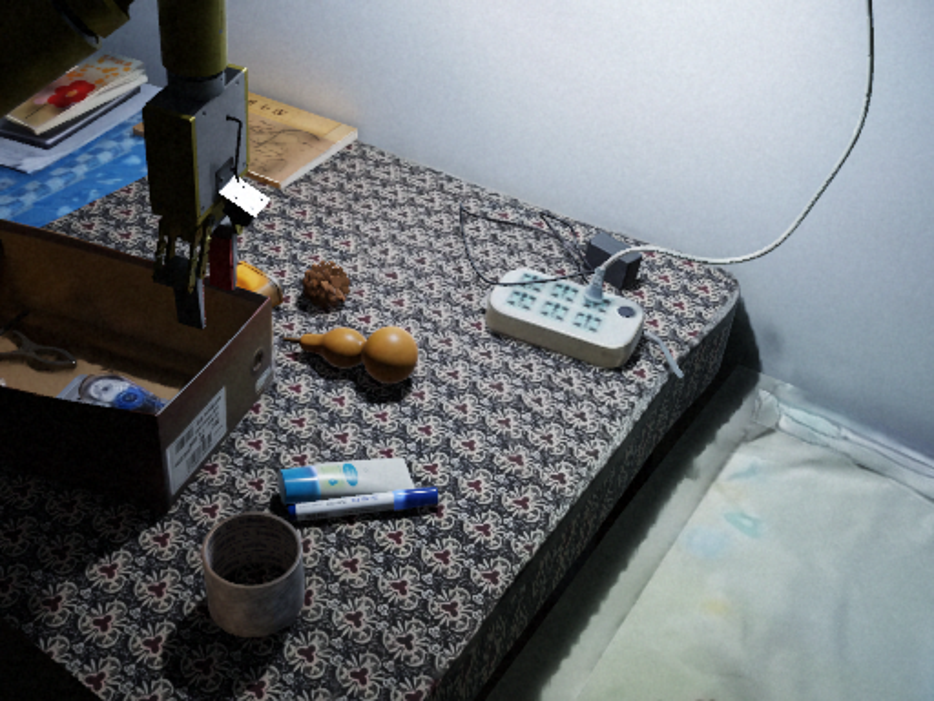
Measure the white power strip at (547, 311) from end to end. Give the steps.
Physical size: about 17.0 cm
Edges: (490, 294), (638, 340)
Size in pixels = sqrt((638 - 490)^2 + (340 - 294)^2) = 155 px
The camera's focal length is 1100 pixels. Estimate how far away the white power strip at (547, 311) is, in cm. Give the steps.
Depth = focal length * physical size / size in pixels = 1100 * 17.0 / 155 = 120.6 cm
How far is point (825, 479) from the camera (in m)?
1.24
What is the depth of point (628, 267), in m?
1.26
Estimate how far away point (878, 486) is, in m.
1.23
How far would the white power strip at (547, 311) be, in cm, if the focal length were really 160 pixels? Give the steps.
Depth = focal length * physical size / size in pixels = 160 * 17.0 / 155 = 17.5 cm
